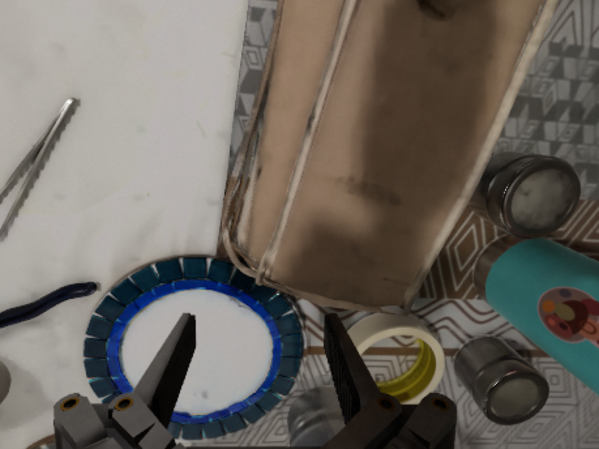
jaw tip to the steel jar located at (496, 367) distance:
24.8 cm
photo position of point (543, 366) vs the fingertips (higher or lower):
lower
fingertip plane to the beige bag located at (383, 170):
1.3 cm
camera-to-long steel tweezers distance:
23.8 cm
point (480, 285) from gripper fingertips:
22.3 cm
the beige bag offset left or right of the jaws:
right 7.7 cm
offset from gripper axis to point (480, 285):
right 20.1 cm, down 2.1 cm
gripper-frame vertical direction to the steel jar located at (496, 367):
down
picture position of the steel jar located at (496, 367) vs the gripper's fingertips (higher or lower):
lower
